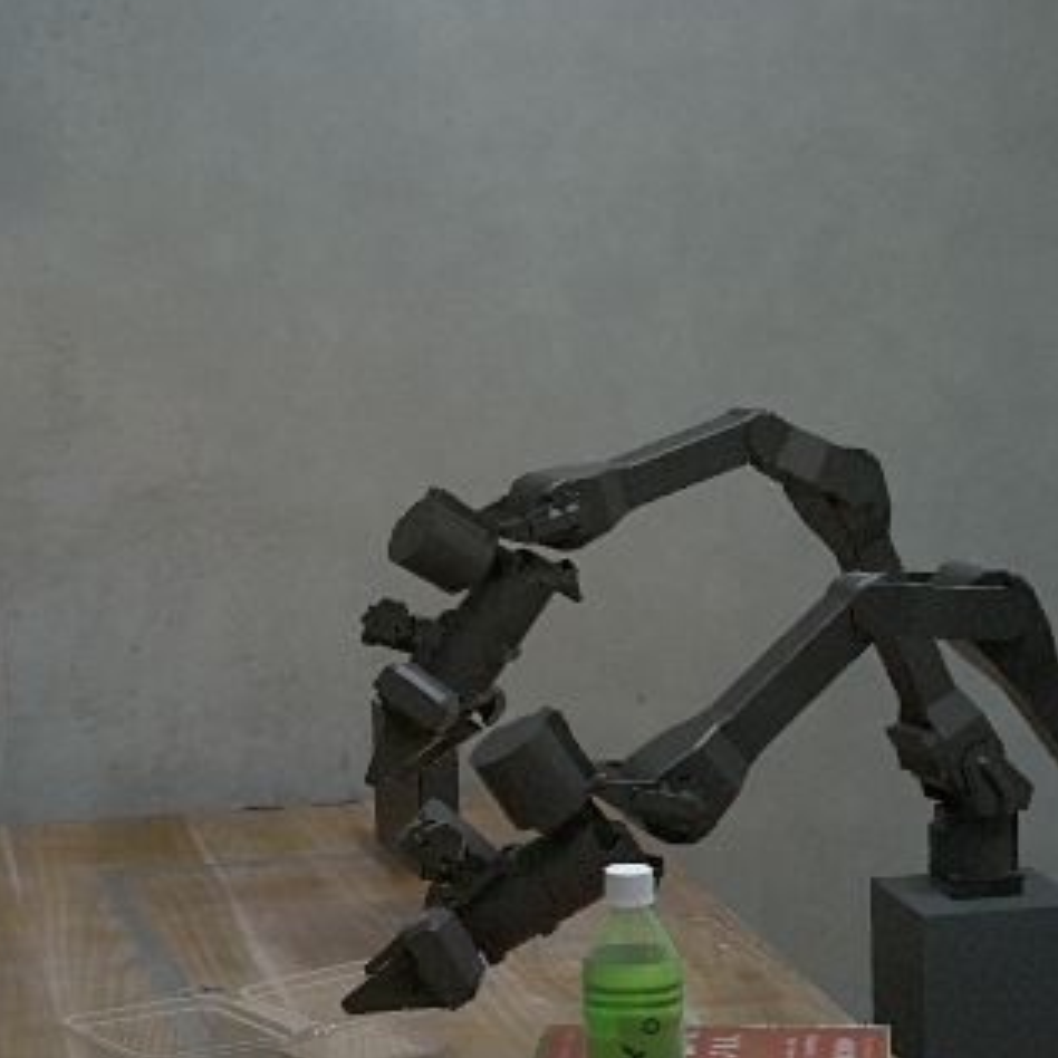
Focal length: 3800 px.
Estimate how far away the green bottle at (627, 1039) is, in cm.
233.5
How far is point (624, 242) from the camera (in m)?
3.553
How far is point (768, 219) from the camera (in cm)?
356.8
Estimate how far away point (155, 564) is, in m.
3.535
